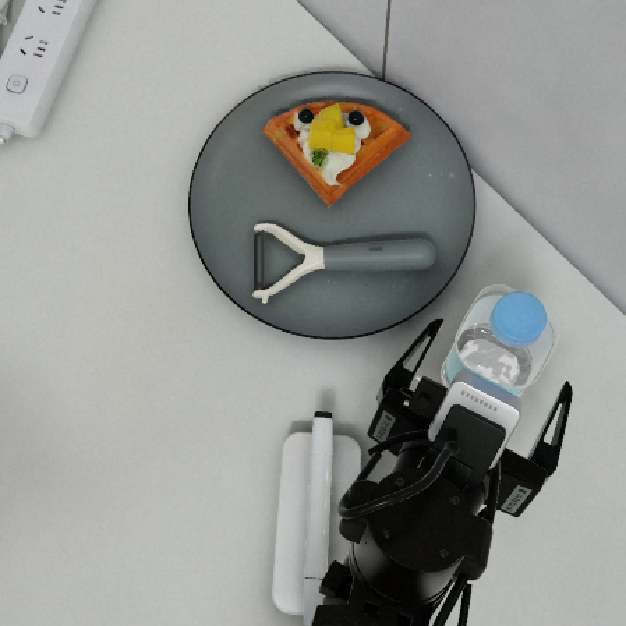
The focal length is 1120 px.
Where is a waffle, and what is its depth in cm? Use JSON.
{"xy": [350, 138], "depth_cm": 85.4}
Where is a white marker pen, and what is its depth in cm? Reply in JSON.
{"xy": [314, 561], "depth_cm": 77.2}
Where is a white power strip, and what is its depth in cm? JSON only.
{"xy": [10, 110], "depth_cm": 93.2}
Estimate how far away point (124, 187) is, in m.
0.932
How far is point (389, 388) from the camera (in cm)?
70.8
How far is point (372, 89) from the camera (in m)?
0.914
